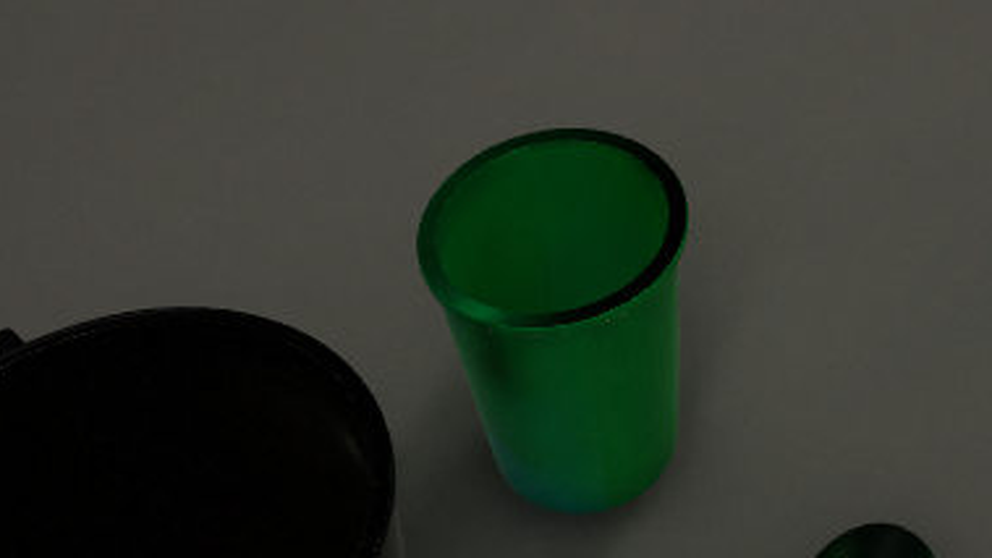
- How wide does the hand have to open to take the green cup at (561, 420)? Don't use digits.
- fifty-three millimetres
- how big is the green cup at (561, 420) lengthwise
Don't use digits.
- ninety-two millimetres
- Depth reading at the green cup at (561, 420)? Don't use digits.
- five hundred fifty-two millimetres
